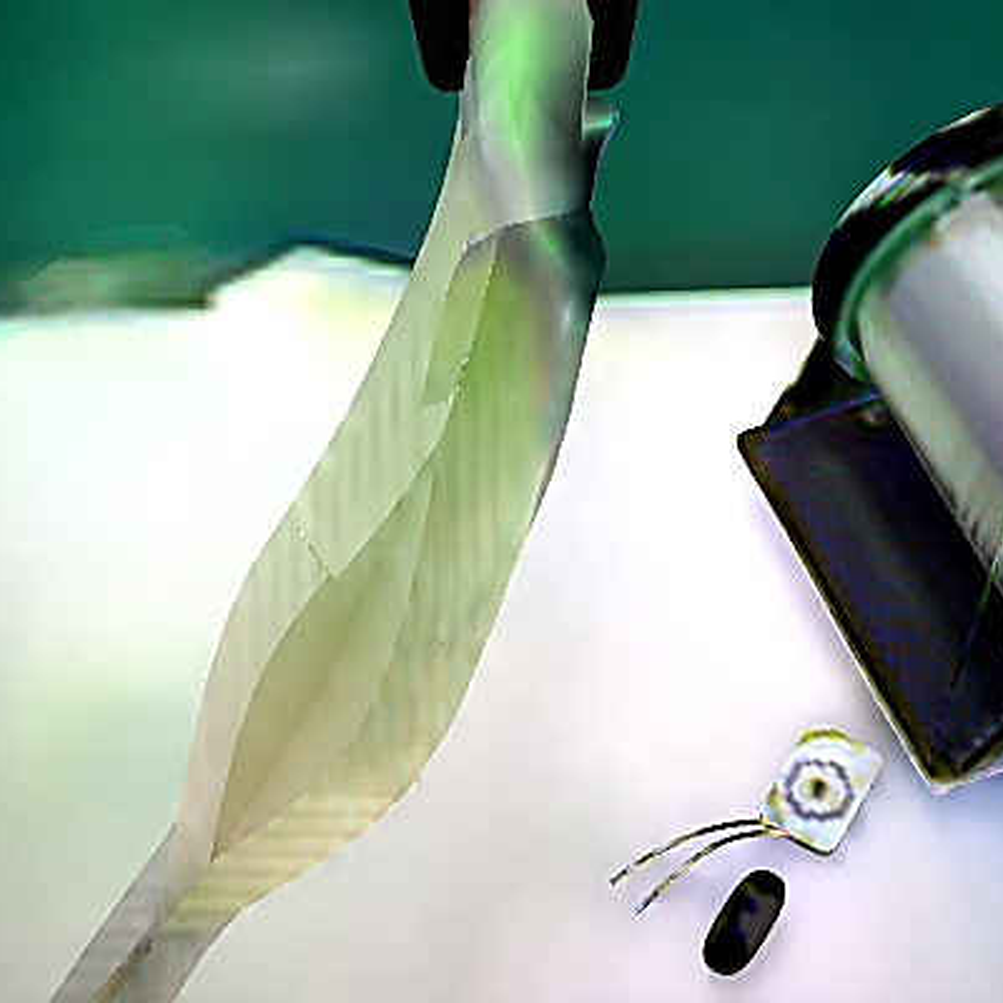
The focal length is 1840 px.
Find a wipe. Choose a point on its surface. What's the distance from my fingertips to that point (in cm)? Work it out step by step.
Where the fingertips would meet: at (492, 966), depth ≈ 11.4 cm
Wipe: at (319, 663), depth ≈ 14.6 cm
Forward = object depth - fingertip depth = 14.6 - 11.4 = 3.2 cm
Right of the fingertips ≈ -1.5 cm
Down from the fingertips ≈ -1.6 cm
Total distance = √(forward² + right² + down²) = √(3.2² + (-1.5)² + (-1.6)²) = 3.9 cm
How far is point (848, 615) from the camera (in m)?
0.346
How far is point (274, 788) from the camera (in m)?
0.150
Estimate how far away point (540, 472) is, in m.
0.152
